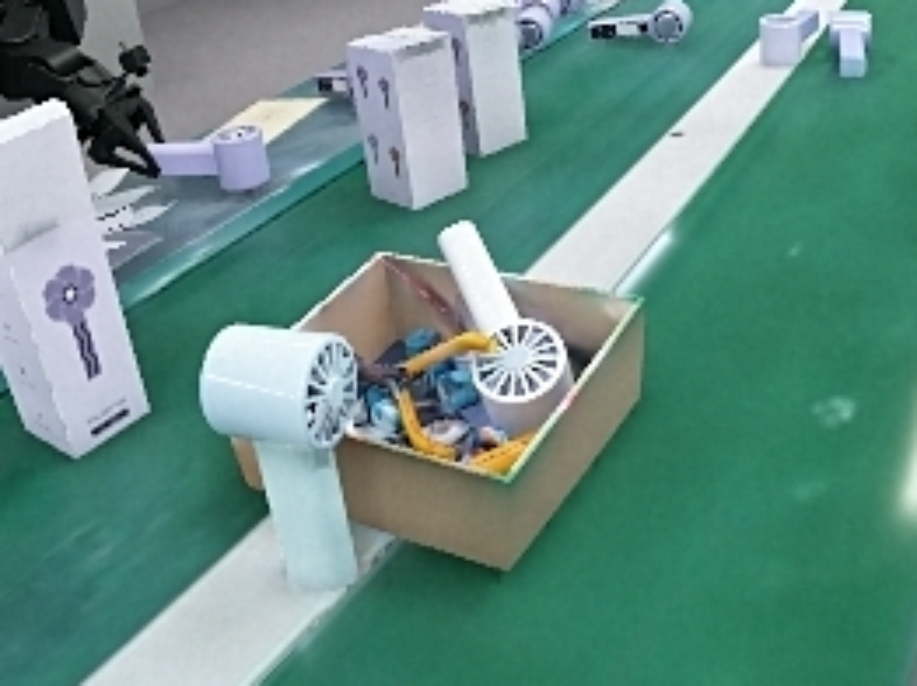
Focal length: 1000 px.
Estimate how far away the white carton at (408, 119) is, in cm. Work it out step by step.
Real size ~ 17.8 cm
Opposite edges: (396, 28), (421, 205)
Apparent size = sqrt((421 - 396)**2 + (205 - 28)**2) = 179 px
Depth = focal length * real size / apparent size = 1000 * 17.8 / 179 = 99.4 cm
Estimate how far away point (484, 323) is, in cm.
61.0
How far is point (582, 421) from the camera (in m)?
0.566
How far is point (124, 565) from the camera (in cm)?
58.0
